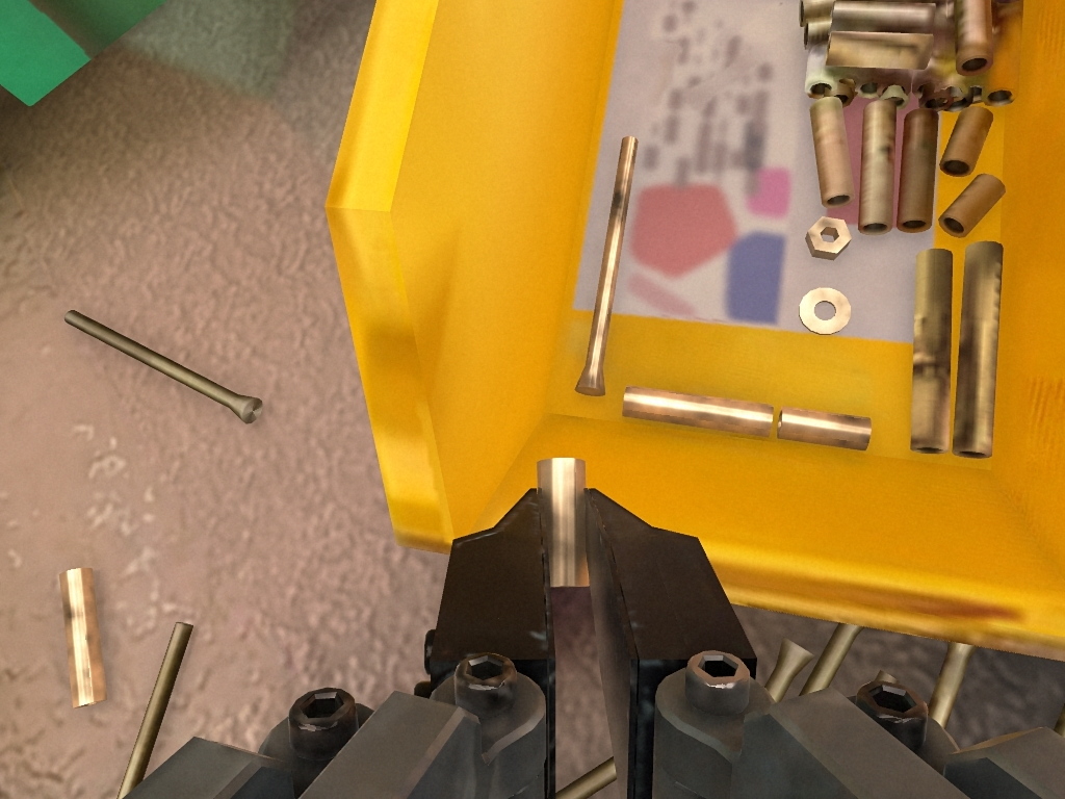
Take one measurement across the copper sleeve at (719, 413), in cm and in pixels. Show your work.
Actual size ≈ 3.7 cm
Edge pixels: (623, 401), (772, 421)
Size in pixels = √((772 - 623)² + (421 - 401)²) = 150 px
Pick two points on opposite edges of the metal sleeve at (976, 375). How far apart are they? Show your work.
Actual size ≈ 5.5 cm
Edge pixels: (971, 457), (985, 240)
Size in pixels = √((985 - 971)² + (457 - 240)²) = 217 px
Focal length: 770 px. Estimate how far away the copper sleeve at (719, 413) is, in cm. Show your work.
Depth = focal length · actual size / size in pixels = 770 · 3.7 / 150 = 19.0 cm
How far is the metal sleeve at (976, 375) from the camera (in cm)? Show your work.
Depth = focal length · actual size / size in pixels = 770 · 5.5 / 217 = 19.5 cm
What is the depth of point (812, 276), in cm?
20.7
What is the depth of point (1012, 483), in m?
0.18
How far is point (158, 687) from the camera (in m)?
0.21
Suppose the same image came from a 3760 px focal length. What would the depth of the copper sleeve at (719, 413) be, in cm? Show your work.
Depth = focal length · actual size / size in pixels = 3760 · 3.7 / 150 = 92.7 cm
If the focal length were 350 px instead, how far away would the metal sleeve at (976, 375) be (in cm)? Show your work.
Depth = focal length · actual size / size in pixels = 350 · 5.5 / 217 = 8.9 cm
